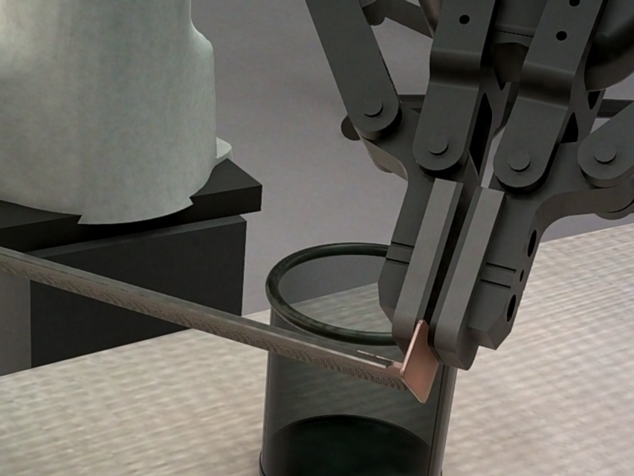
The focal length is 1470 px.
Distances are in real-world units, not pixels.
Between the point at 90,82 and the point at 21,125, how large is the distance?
1.94 inches

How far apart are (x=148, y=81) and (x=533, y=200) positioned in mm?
539

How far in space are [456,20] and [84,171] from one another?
533mm

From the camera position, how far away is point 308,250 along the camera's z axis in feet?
2.118

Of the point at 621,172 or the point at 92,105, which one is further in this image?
the point at 92,105

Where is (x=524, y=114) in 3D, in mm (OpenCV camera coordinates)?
(47, -28, 332)

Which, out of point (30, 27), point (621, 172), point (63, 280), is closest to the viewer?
point (621, 172)

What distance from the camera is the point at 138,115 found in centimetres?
84.6

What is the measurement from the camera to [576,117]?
34.0 cm

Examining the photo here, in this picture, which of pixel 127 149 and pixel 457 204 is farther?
pixel 127 149

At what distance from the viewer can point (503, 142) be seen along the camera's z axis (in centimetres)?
33.1

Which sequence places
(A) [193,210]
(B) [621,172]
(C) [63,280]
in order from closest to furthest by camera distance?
(B) [621,172], (C) [63,280], (A) [193,210]

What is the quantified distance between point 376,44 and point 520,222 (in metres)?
0.059

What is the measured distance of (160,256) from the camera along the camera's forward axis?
0.879 meters

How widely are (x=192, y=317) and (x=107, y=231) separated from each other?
52.0cm

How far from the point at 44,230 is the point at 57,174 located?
0.034m

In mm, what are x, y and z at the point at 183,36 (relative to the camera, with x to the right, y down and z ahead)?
(-78, -118, 859)

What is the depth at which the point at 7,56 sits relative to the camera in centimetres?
83.7

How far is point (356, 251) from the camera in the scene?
2.146ft

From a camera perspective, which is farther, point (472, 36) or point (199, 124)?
point (199, 124)

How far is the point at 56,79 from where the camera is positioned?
83.1cm

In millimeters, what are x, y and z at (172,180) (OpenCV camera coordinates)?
(-86, -34, 871)

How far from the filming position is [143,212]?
86.1 centimetres
